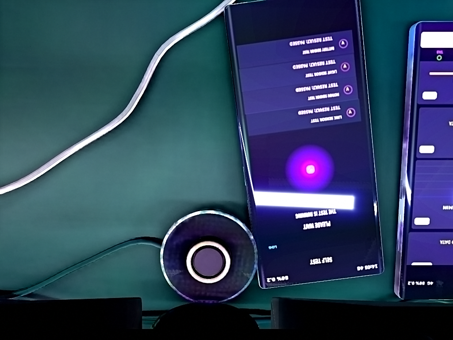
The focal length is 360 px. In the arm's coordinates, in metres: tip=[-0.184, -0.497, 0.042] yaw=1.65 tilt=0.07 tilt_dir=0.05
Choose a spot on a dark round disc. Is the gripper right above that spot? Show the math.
Dark round disc: pixel (218, 277)
Going straight down, the gripper lands at: (215, 233)
Offset right in the picture ~ 0.001 m
Offset up in the picture ~ -0.023 m
Picture right, in the arm's axes = (cos(yaw), sin(yaw)) = (cos(1.65), sin(1.65)) = (-0.079, 0.997)
Picture up, in the arm's axes = (-sin(yaw), cos(yaw)) = (-0.997, -0.079)
Move = offset right * picture right + offset up * picture up = 0.001 * (-0.079, 0.997) + (-0.023) * (-0.997, -0.079) = (0.023, 0.003) m
Goal = tip + move = (-0.184, -0.497) + (0.023, 0.003) = (-0.161, -0.494) m
Length of the move = sqrt(0.023**2 + 0.003**2) = 0.023 m
Lined up (within 0.02 m)? 0.023 >= 0.02, so no
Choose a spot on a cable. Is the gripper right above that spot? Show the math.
Cable: pixel (97, 256)
Going straight down, the gripper lands at: (215, 233)
Offset right in the picture ~ -0.072 m
Offset up in the picture ~ -0.017 m
Picture right, in the arm's axes = (cos(yaw), sin(yaw)) = (cos(1.65), sin(1.65)) = (-0.079, 0.997)
Picture up, in the arm's axes = (-sin(yaw), cos(yaw)) = (-0.997, -0.079)
Move = offset right * picture right + offset up * picture up = -0.072 * (-0.079, 0.997) + (-0.017) * (-0.997, -0.079) = (0.023, -0.070) m
Goal = tip + move = (-0.184, -0.497) + (0.023, -0.070) = (-0.161, -0.567) m
Length of the move = sqrt(0.023**2 + (-0.070)**2) = 0.074 m
Lined up (within 0.02 m)? 0.074 >= 0.02, so no
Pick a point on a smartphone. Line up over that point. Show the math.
Smartphone: pixel (298, 243)
Going straight down, the gripper lands at: (215, 233)
Offset right in the picture ~ 0.047 m
Offset up in the picture ~ -0.008 m
Picture right, in the arm's axes = (cos(yaw), sin(yaw)) = (cos(1.65), sin(1.65)) = (-0.079, 0.997)
Picture up, in the arm's axes = (-sin(yaw), cos(yaw)) = (-0.997, -0.079)
Move = offset right * picture right + offset up * picture up = 0.047 * (-0.079, 0.997) + (-0.008) * (-0.997, -0.079) = (0.004, 0.047) m
Goal = tip + move = (-0.184, -0.497) + (0.004, 0.047) = (-0.180, -0.450) m
Length of the move = sqrt(0.004**2 + 0.047**2) = 0.047 m
Lined up before the move (within 0.02 m)? 0.047 >= 0.02, so no
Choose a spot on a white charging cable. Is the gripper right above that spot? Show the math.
White charging cable: pixel (58, 158)
Going straight down, the gripper lands at: (215, 233)
Offset right in the picture ~ -0.091 m
Offset up in the picture ~ 0.041 m
Picture right, in the arm's axes = (cos(yaw), sin(yaw)) = (cos(1.65), sin(1.65)) = (-0.079, 0.997)
Picture up, in the arm's axes = (-sin(yaw), cos(yaw)) = (-0.997, -0.079)
Move = offset right * picture right + offset up * picture up = -0.091 * (-0.079, 0.997) + 0.041 * (-0.997, -0.079) = (-0.034, -0.094) m
Goal = tip + move = (-0.184, -0.497) + (-0.034, -0.094) = (-0.218, -0.591) m
Length of the move = sqrt((-0.034)**2 + (-0.094)**2) = 0.100 m
Lined up (within 0.02 m)? 0.100 >= 0.02, so no
